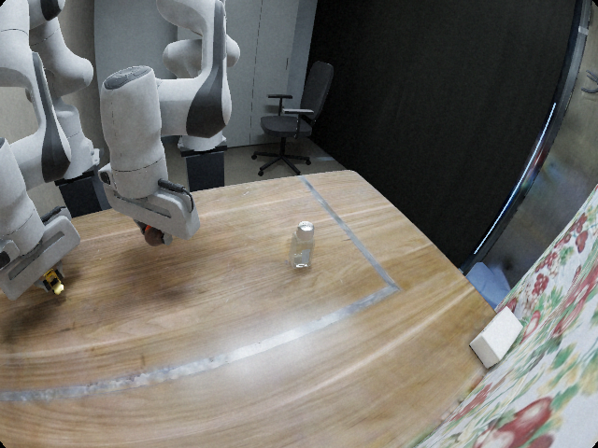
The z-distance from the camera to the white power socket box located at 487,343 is 36cm.
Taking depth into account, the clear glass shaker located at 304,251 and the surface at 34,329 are 59cm apart.
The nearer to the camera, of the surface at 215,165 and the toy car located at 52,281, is the toy car located at 52,281.
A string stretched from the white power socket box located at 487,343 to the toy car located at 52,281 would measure 85cm.
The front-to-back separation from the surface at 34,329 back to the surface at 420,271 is 28cm.
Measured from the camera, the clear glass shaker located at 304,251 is 48cm away.
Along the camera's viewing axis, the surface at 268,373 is 34cm out.
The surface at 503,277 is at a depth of 138cm.
